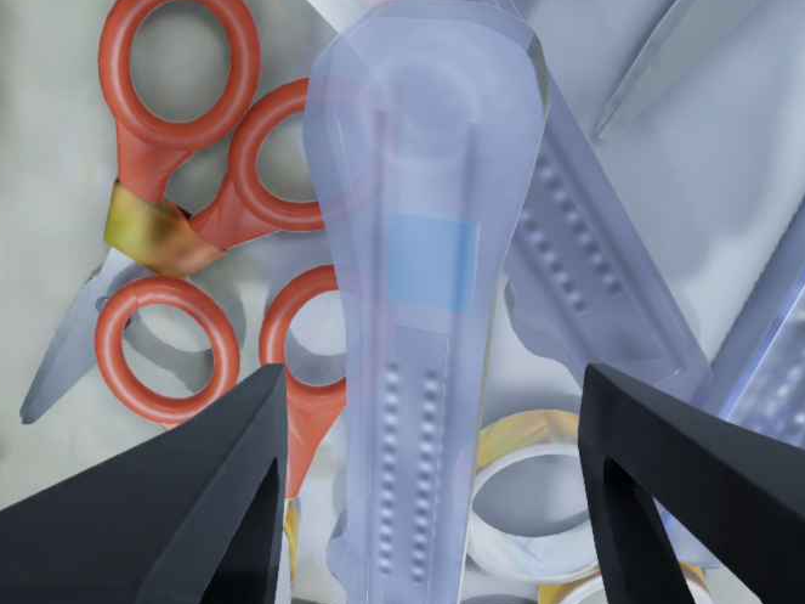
Relative to the gripper's current aim, how far over and up or down is the orange scissors near (160, 246)? Answer in metres.
0.046 meters left; 0.009 meters up
tool tip to the spot at (781, 304), distance please
Answer in metres.
roughly 0.070 meters
After a 0.08 meters push forward along its pointing axis, is the end effector still shy of the orange scissors near (160, 246)?
no
